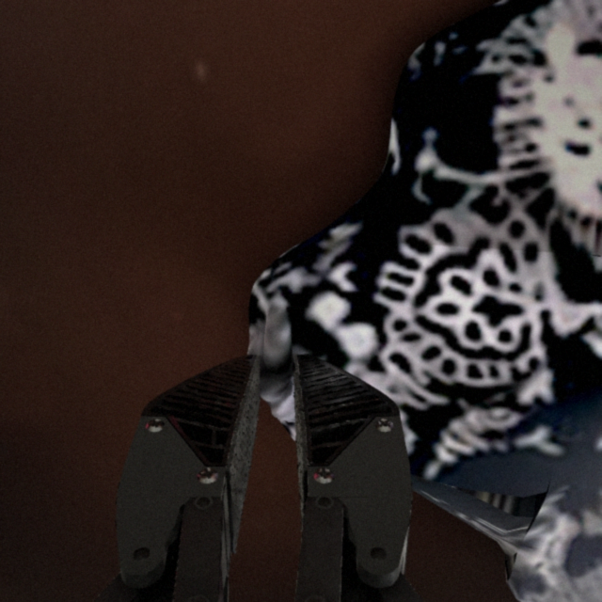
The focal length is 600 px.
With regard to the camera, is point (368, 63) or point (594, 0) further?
point (368, 63)

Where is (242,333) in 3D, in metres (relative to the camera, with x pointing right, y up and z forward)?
(-0.025, -0.014, 0.257)

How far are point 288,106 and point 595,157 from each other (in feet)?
0.338

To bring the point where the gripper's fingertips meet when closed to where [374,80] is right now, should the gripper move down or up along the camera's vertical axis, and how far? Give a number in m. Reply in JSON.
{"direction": "up", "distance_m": 0.098}

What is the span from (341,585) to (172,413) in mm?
64

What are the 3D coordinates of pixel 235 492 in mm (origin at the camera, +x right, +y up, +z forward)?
(-16, -47, 147)

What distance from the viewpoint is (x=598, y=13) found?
0.571ft

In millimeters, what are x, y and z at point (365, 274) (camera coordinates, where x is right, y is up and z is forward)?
(21, 9, 194)

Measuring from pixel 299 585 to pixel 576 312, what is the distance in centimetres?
12.9

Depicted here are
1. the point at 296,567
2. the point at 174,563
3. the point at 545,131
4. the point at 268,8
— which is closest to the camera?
the point at 174,563

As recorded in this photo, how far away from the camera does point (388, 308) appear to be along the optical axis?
198 millimetres

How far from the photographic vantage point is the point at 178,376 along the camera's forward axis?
0.888ft

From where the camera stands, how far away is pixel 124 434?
289 mm

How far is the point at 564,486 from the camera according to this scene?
0.710 feet

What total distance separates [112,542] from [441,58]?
28.4cm

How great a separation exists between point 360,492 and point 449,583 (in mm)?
205

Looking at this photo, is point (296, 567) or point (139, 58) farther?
point (296, 567)

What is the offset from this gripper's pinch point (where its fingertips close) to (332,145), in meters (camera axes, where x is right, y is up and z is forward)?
(0.019, 0.079, 0.012)

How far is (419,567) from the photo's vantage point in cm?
29.8

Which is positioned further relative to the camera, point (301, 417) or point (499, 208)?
point (499, 208)

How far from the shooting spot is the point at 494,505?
0.216 meters

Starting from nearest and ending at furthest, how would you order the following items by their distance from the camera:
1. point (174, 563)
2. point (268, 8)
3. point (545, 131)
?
point (174, 563)
point (545, 131)
point (268, 8)

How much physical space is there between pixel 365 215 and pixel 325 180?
0.036 meters

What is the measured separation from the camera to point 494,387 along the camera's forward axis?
204 mm

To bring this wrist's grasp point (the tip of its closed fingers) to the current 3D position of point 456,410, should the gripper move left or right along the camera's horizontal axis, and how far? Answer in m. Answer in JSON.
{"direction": "right", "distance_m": 0.062}

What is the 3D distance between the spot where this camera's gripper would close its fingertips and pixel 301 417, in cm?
5.2

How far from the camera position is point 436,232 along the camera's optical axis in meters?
0.189
